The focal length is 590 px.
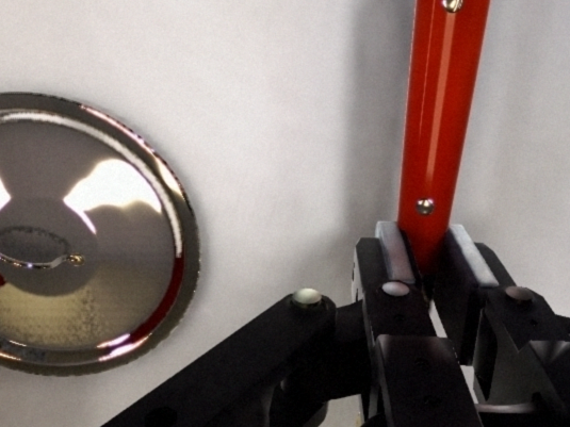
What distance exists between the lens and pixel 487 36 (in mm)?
164

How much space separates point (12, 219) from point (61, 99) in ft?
0.14

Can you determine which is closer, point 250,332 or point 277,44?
point 250,332

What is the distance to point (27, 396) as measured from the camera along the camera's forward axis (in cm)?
22.1

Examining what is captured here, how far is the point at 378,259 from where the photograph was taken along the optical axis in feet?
0.48

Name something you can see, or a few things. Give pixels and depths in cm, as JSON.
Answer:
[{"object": "silver lid", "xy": [57, 229], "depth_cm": 19.0}]

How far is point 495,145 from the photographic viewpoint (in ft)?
0.58

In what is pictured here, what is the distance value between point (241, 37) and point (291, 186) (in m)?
0.05

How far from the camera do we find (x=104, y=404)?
22.1cm

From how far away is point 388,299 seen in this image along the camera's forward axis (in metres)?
0.12

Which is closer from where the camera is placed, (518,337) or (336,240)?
(518,337)

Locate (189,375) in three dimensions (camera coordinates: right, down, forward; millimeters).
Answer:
(-15, 26, 96)

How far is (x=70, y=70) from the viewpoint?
0.572ft

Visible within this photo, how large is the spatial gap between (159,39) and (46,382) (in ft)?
0.42

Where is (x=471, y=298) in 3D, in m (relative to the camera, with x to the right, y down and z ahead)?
(0.042, 0.019, 0.129)

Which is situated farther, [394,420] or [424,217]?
[424,217]

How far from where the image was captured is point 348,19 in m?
0.16

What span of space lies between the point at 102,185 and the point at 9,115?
3.3 centimetres
